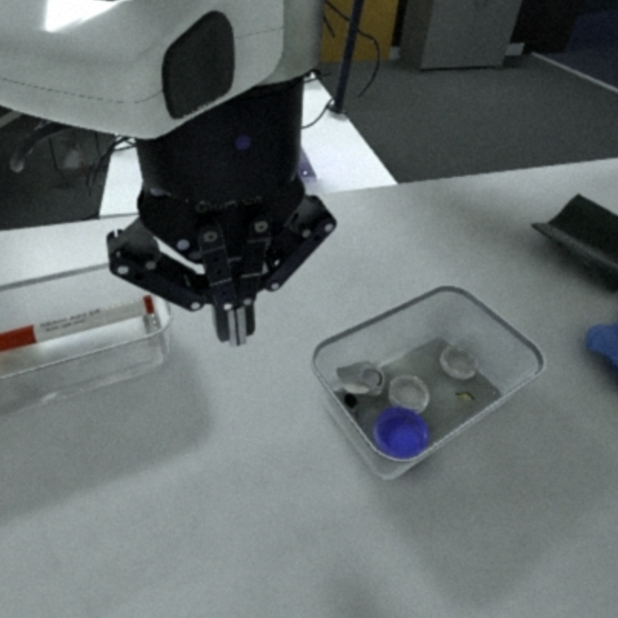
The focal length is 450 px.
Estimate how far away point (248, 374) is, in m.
0.387
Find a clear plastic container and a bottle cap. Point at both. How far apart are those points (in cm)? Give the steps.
Clear plastic container: pixel (495, 378), depth ≈ 39.3 cm
Bottle cap: pixel (417, 400), depth ≈ 37.1 cm
Gap in the image plane ≈ 7.5 cm
Depth gap = 39.3 - 37.1 = 2.2 cm
Straight-line distance = √(gap in the image plane² + depth gap²) = √(7.5² + 2.2²) = 7.8 cm
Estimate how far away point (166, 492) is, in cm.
30.7
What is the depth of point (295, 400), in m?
0.369
